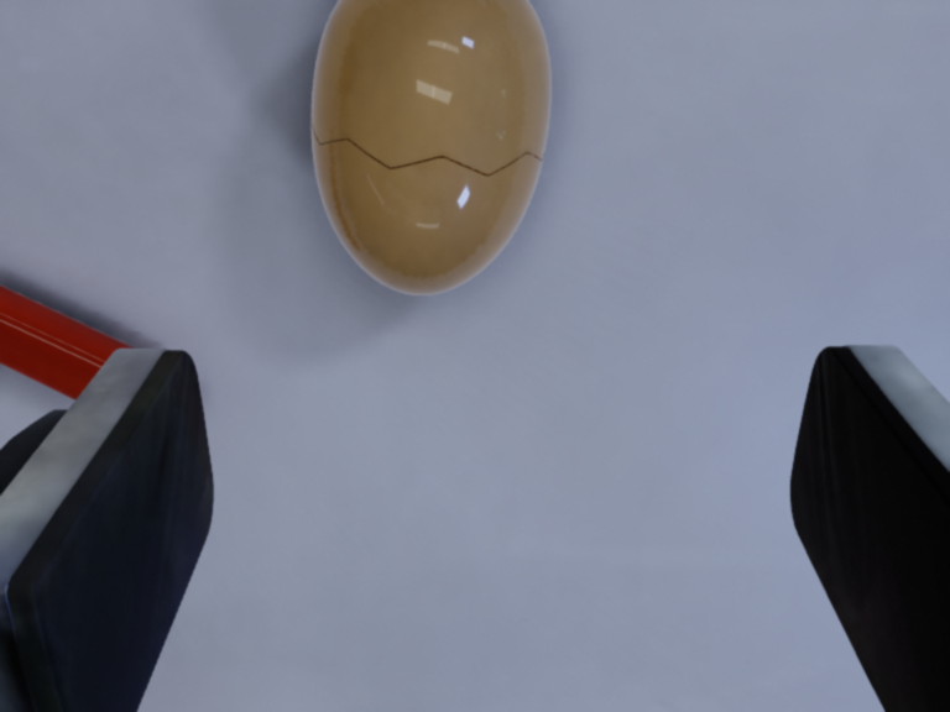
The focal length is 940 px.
How much does the wrist need to advance for the fingertips to be even with the brown egg near (466, 223)? No need to be exact. Reply in plain English. Around 7 cm forward.
gap between jaw tips and point (688, 707)? No need to be exact. Reply in plain English. Approximately 22 cm.
TCP to point (833, 643), side/vertical/depth components? No need to be exact. Reply in plain English. It's 10 cm to the right, 15 cm down and 12 cm forward.
How far is point (495, 695) from the end effector fingertips? No need to be exact. Reply in plain English. roughly 21 cm
